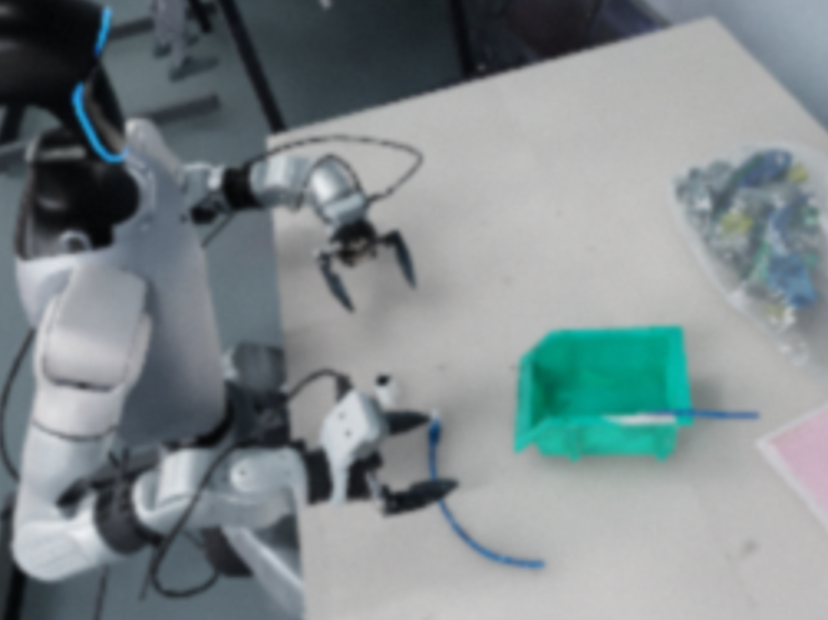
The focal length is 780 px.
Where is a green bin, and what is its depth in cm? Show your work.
Position in the image: (559, 371)
Edge pixels: (517, 394), (688, 394)
Apparent span = 688 − 517 = 171 px
Actual span ≈ 17.9 cm
Depth = focal length × actual span / apparent span = 780 × 17.9 / 171 = 81.6 cm
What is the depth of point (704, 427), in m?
0.818
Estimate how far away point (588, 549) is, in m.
0.749
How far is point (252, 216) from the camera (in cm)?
245.6
